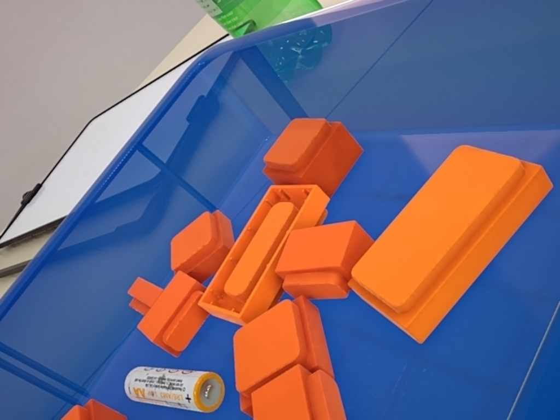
Q: Need the closer of the white battery at (146, 383) and the long orange block at (482, 214) to the camera.
A: The long orange block.
Q: Can you see whether the stepped orange block at (164, 326) or point (151, 99) is farther from the camera?
A: Point (151, 99).
Q: please estimate depth for the square dark orange block at (314, 162)
A: Approximately 225mm.
Q: Is point (371, 262) in front of point (183, 232), as seen from the camera?
A: Yes.
Q: Identify the one closer to the camera: point (25, 219) or point (205, 231).
A: Point (205, 231).
Q: How far is the square dark orange block at (314, 162) located from the stepped orange block at (164, 326)?
A: Approximately 95mm.
